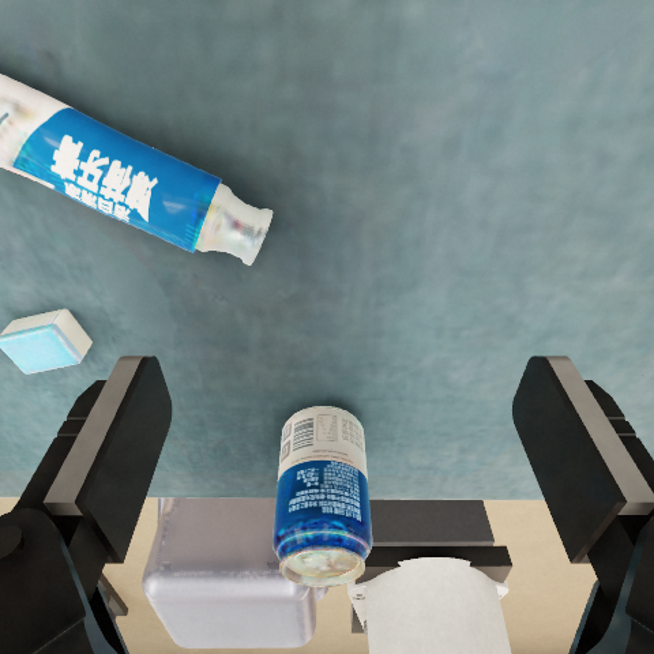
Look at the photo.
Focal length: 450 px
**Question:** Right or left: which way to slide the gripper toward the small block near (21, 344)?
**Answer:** left

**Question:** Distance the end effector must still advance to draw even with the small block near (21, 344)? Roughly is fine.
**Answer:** approximately 13 centimeters

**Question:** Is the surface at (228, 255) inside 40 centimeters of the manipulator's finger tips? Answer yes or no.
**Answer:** yes

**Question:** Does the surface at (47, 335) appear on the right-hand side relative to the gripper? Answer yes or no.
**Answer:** no

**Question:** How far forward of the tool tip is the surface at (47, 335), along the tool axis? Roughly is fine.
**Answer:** approximately 13 centimeters

